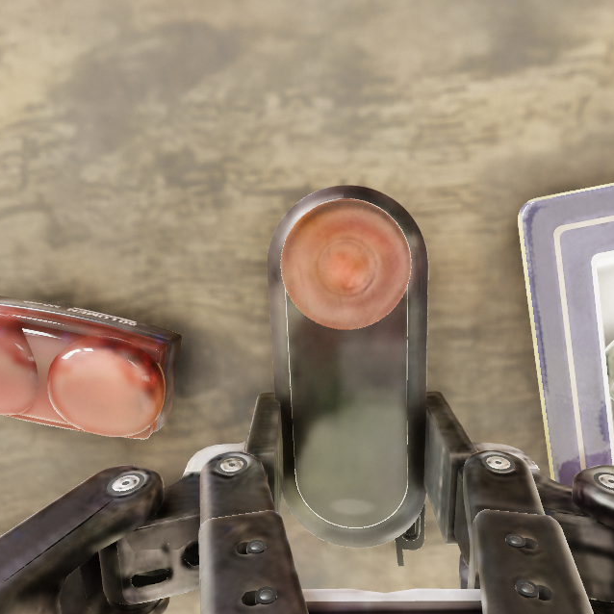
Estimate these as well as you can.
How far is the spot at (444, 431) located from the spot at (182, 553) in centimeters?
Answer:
About 6.1 centimeters.
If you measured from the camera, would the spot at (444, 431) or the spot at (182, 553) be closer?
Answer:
The spot at (182, 553).
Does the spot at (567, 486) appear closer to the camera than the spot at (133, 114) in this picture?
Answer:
Yes.
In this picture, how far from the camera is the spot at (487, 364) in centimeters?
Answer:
About 17.3 centimeters.
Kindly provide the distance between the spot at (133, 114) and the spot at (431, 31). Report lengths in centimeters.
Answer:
About 9.6 centimeters.
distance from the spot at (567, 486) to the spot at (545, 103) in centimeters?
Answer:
About 11.5 centimeters.
